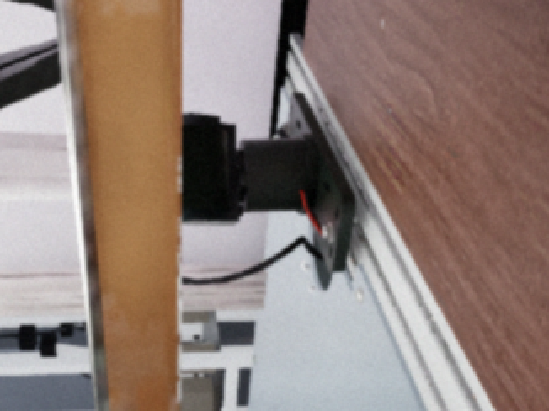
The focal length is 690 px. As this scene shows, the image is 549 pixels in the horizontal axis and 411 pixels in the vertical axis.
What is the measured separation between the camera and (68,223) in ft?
2.835

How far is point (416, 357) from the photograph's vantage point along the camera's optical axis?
1.443ft

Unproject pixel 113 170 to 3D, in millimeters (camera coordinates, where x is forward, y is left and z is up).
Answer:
(72, 17, 4)

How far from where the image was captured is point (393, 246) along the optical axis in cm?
49.0

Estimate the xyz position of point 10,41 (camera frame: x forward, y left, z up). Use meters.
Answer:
(0.726, 0.287, 0.179)

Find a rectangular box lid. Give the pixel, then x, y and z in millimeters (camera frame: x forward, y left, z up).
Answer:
(133,260), at (79, 17, -6)

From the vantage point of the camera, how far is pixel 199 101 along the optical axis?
0.805 m

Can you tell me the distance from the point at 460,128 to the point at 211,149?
8.90 inches

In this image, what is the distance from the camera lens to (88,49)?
6.5 centimetres

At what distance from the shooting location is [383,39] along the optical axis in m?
0.490

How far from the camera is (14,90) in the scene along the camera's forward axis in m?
0.239

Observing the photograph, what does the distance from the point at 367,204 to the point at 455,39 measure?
170mm

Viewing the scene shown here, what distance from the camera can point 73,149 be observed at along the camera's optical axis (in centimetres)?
6.9
